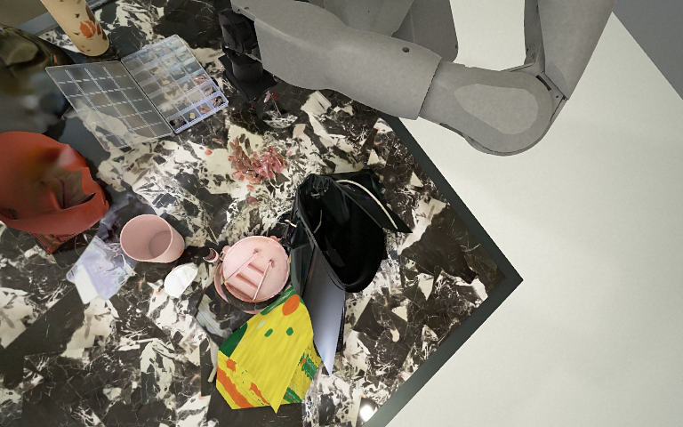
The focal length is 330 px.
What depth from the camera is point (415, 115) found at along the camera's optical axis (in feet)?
1.633

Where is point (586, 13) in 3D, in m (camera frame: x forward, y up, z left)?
(0.404, 0.243, -0.298)

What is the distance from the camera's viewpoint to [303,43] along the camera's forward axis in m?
0.477

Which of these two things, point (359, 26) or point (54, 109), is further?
point (359, 26)

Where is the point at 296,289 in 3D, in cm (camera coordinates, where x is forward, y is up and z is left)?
(67.4, -15.4, 9.1)

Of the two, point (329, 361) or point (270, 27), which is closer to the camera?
point (270, 27)

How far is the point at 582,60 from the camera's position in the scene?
42.7 centimetres

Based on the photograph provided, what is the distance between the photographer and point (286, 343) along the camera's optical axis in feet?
2.102

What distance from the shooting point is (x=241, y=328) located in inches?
25.90

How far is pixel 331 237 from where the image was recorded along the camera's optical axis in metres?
0.750

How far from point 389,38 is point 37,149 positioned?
2.189ft

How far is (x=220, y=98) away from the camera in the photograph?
2.503ft

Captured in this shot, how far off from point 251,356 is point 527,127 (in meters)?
0.596

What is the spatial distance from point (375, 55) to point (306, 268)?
408 mm

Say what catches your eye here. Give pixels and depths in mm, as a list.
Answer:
- black bag (334, 205): 734 mm
- pink round case (261, 276): 704 mm
- rust-red container (64, 192): 630 mm
- clear compartment box (122, 116): 674 mm
- white rounded block (179, 277): 657 mm
- cream speckled cylinder (74, 20): 627 mm

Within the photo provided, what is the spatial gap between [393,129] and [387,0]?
305mm

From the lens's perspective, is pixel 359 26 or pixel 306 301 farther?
pixel 359 26

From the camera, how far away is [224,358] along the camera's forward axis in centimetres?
62.7
